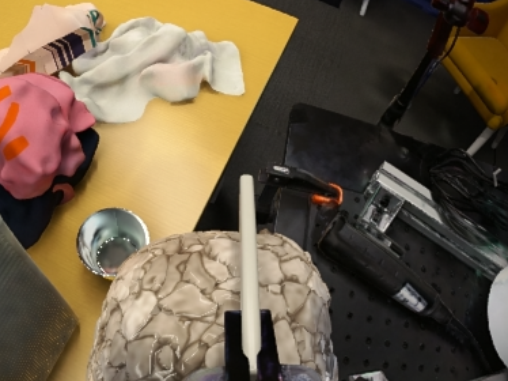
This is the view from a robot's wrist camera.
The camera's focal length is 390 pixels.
Looking at the image, is the pink cloth at (48, 108) situated on the gripper's left or right? Answer: Left
In the wrist camera, up or down from the end effector centerline, how far is the pink cloth at (48, 108)? Answer: Up 0.045 m
